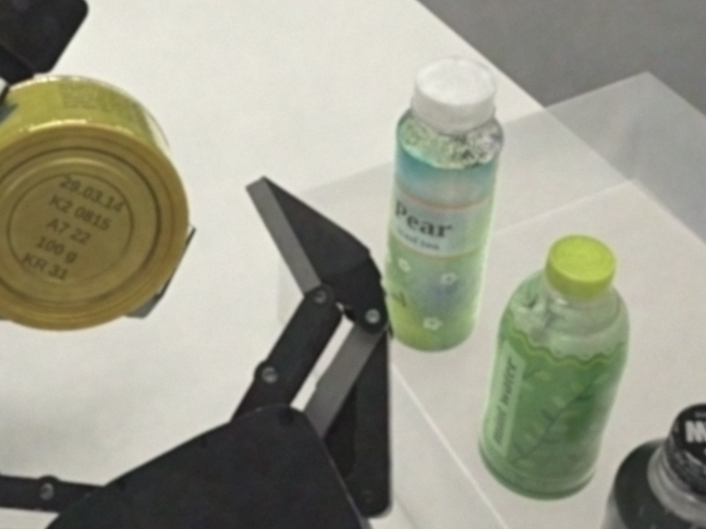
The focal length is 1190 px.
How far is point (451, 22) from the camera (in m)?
2.258
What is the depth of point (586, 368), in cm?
54.0
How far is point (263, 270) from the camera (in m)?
0.747
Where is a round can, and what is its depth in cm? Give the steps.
Position in the image: (34, 224)
Edge pixels: (20, 82), (101, 325)
Size in pixels = √((101 - 20)² + (325 - 82)²) = 256 px
Real size ≈ 8.0 cm
Depth = focal length · real size / size in pixels = 1190 · 8.0 / 256 = 37.2 cm
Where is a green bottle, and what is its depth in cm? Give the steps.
Position in the image: (547, 332)
Edge pixels: (490, 371), (615, 404)
Size in pixels = √((615 - 490)² + (404 - 371)²) = 129 px
Real size ≈ 5.9 cm
Depth = focal length · real size / size in pixels = 1190 · 5.9 / 129 = 54.4 cm
